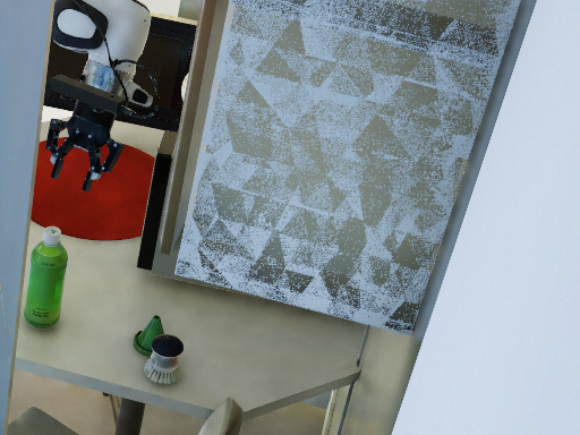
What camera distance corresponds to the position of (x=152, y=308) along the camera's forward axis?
2758 millimetres

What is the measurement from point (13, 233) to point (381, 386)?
60.6cm

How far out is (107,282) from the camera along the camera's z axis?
2.794 m

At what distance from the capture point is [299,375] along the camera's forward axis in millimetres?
2687

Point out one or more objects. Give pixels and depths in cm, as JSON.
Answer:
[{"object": "green bottle", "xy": [47, 308], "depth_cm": 261.3}]

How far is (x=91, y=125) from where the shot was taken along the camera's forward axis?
2.579m

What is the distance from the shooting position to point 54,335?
264.0 cm

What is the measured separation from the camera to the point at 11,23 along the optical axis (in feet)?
5.230

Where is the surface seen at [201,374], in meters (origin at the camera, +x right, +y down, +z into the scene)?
(-0.163, 0.288, 2.635)

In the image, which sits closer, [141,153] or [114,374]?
[114,374]

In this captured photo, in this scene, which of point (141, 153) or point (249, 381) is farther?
point (141, 153)

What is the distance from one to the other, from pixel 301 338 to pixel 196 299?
0.723ft

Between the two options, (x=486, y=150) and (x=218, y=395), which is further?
(x=218, y=395)

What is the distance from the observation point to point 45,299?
8.527 ft

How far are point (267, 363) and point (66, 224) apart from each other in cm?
53.1

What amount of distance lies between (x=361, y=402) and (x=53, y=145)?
0.729m

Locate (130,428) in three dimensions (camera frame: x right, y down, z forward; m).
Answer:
(-0.355, 0.471, 3.199)

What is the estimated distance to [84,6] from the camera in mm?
2513
